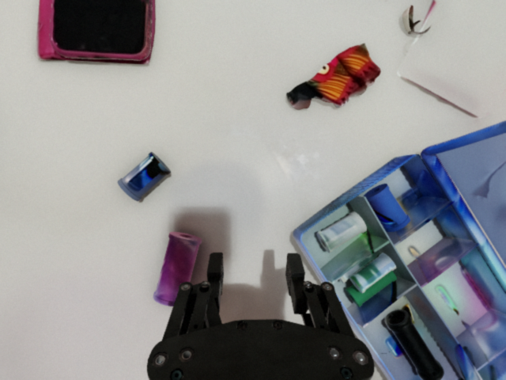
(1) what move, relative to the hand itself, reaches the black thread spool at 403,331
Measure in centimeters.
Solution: 12 centimeters to the right / 8 centimeters down / 2 centimeters forward
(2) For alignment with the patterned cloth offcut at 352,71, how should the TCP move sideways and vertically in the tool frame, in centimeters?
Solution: 9 centimeters to the right / 11 centimeters up
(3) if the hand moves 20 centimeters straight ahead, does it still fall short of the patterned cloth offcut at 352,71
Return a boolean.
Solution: False
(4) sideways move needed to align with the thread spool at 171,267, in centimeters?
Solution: 6 centimeters to the left
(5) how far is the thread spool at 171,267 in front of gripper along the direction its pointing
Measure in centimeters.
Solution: 3 centimeters
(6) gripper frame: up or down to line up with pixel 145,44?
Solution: Up
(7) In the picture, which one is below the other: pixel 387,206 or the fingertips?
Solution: The fingertips
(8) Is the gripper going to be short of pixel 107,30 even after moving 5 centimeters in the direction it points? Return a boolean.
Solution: True
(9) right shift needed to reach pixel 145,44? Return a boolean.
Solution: False
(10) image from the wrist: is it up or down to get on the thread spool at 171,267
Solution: Down
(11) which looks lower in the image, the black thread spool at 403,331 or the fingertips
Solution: The black thread spool at 403,331
